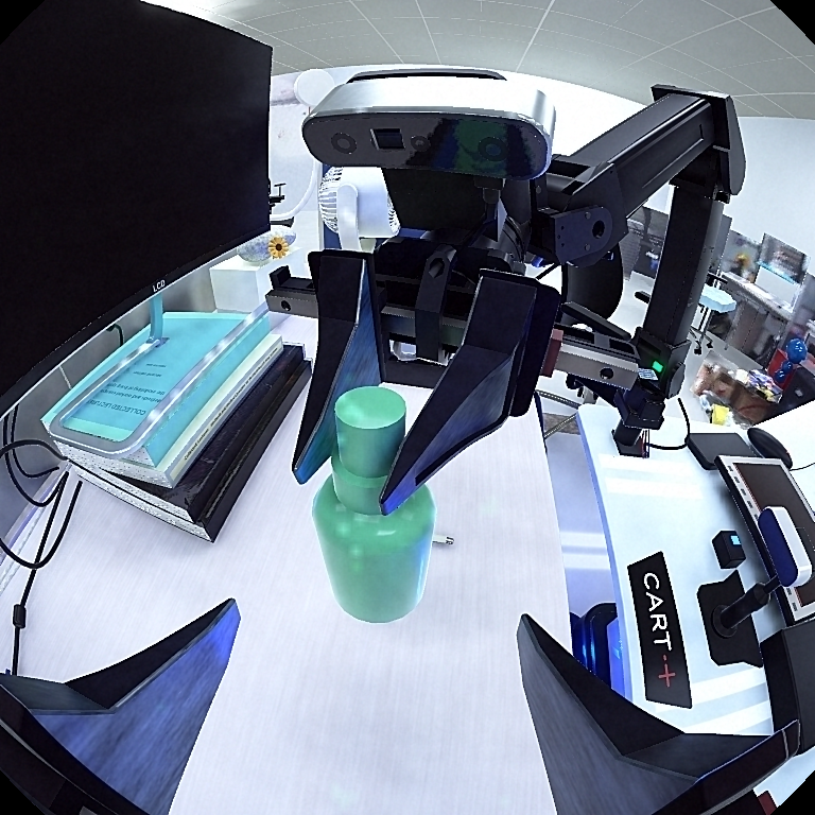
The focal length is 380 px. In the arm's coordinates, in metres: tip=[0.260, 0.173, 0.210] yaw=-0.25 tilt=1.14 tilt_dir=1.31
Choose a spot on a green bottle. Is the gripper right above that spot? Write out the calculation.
Green bottle: at (370, 542)
Spot straight below the gripper: (381, 701)
Offset right in the picture ≈ -0.004 m
Offset up in the picture ≈ 0.030 m
Picture right, in the arm's axes = (cos(yaw), sin(yaw)) = (cos(-0.25), sin(-0.25)) = (0.969, -0.247)
Picture up, in the arm's axes = (-sin(yaw), cos(yaw)) = (0.247, 0.969)
Move = offset right × picture right + offset up × picture up = -0.004 × (0.969, -0.247) + 0.030 × (0.247, 0.969) = (0.004, 0.030) m
New position = tip + move = (0.260, 0.173) + (0.004, 0.030) = (0.264, 0.203) m
Distance to move = √(0.004² + 0.030²) = 0.030 m
Lined up (within 0.02 m)? 0.030 ≥ 0.02, so no
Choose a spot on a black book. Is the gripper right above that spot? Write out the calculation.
Black book: at (224, 499)
Spot straight below the gripper: (381, 701)
Offset right in the picture ≈ -0.161 m
Offset up in the picture ≈ 0.157 m
Picture right, in the arm's axes = (cos(yaw), sin(yaw)) = (cos(-0.25), sin(-0.25)) = (0.969, -0.247)
Picture up, in the arm's axes = (-sin(yaw), cos(yaw)) = (0.247, 0.969)
Move = offset right × picture right + offset up × picture up = -0.161 × (0.969, -0.247) + 0.157 × (0.247, 0.969) = (-0.117, 0.192) m
New position = tip + move = (0.260, 0.173) + (-0.117, 0.192) = (0.143, 0.365) m
Distance to move = √((-0.117)² + 0.192²) = 0.225 m
Lined up (within 0.02 m)? 0.225 ≥ 0.02, so no
